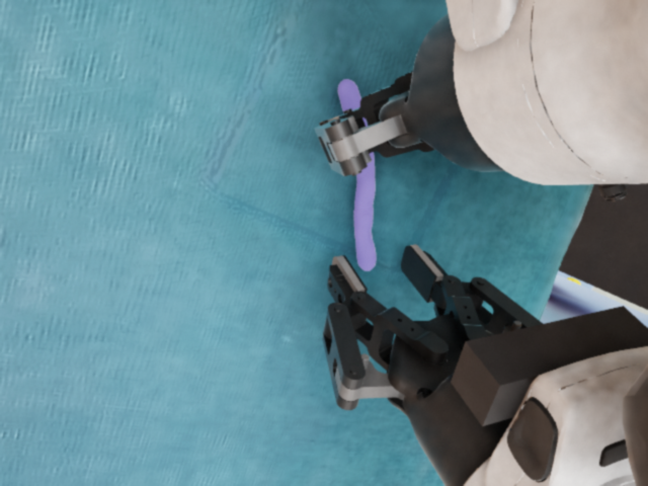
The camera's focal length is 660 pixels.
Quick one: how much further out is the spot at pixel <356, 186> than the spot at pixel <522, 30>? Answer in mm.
242
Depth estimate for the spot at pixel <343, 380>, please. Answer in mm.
340
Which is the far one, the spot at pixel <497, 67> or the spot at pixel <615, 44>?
spot at pixel <497, 67>
